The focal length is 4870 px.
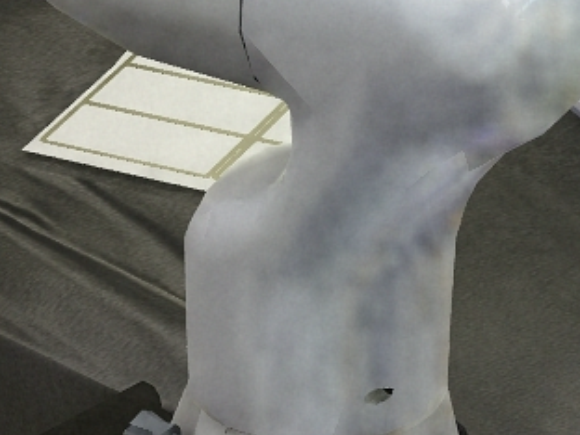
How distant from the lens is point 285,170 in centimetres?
195.4

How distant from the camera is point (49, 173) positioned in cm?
265.3

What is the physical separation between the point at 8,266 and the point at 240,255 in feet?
1.97

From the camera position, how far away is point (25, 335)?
8.232 feet

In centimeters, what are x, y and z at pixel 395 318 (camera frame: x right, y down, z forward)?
(4.3, 4.1, 198.3)

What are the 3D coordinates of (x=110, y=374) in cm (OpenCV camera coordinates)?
(-9.1, 8.0, 246.7)

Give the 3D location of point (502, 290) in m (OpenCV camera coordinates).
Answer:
(0.111, 0.038, 2.531)

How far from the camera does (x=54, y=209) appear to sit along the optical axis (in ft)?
8.59

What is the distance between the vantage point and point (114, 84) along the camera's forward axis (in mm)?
2734

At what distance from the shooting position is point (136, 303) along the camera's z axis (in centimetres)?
251.1

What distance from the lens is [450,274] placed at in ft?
6.60

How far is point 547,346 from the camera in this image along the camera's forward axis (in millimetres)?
2480

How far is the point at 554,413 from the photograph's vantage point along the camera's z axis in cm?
242.2
